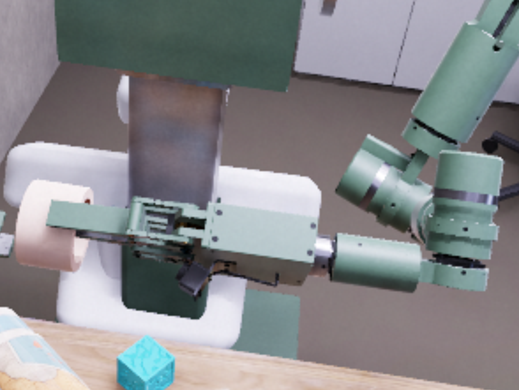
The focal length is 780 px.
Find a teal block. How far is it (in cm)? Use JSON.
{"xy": [142, 359], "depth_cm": 95.0}
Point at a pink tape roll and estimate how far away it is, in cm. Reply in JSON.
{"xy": [29, 247], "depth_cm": 68.6}
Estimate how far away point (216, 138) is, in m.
1.089
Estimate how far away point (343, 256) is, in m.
0.666
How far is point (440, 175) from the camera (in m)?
0.679
